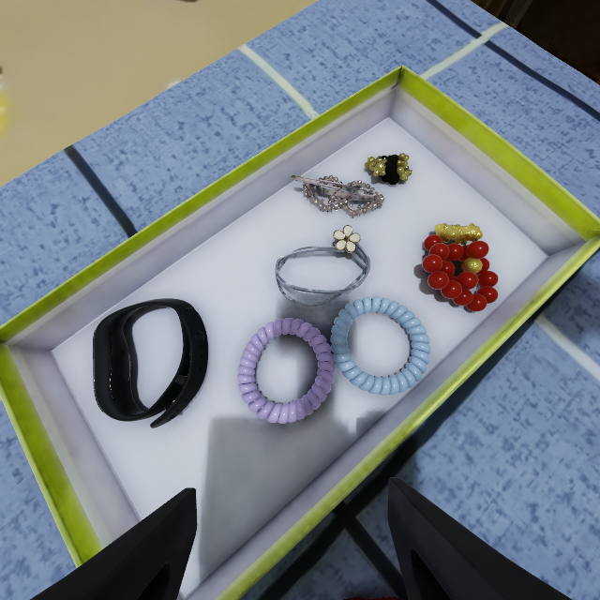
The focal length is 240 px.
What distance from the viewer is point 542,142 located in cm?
17.7

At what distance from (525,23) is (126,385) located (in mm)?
1502

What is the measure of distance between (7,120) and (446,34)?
46.7 cm

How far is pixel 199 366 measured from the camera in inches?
5.13

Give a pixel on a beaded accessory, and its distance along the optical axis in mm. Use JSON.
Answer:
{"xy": [394, 161], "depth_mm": 157}

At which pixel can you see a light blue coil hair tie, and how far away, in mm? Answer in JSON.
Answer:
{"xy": [388, 383], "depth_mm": 126}

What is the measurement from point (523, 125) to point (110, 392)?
0.32m

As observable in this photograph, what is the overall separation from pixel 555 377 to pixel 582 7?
1.31 metres

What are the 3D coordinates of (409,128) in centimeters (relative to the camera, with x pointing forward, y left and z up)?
(17.6, -8.0, 12.6)

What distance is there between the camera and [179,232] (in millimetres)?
141

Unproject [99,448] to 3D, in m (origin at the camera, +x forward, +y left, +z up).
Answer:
(0.128, 0.107, -0.079)

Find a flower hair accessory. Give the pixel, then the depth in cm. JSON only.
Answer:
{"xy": [350, 240], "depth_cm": 14.4}

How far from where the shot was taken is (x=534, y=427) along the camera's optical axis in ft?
0.43

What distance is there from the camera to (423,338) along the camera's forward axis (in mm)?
132

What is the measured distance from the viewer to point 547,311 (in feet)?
0.48

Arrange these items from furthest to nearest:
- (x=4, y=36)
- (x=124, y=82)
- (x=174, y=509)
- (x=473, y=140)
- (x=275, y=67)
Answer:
1. (x=4, y=36)
2. (x=124, y=82)
3. (x=275, y=67)
4. (x=473, y=140)
5. (x=174, y=509)

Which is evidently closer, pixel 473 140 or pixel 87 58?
pixel 473 140

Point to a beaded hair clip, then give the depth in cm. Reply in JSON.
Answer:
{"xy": [351, 193], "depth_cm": 15.5}

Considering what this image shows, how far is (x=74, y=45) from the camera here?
30.6 cm

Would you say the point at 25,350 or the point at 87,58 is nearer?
the point at 25,350

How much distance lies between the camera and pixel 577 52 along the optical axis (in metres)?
0.79

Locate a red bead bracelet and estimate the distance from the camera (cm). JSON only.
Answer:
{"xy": [476, 264], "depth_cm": 13.3}

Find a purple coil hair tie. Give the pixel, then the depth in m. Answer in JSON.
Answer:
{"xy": [270, 412], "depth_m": 0.130}
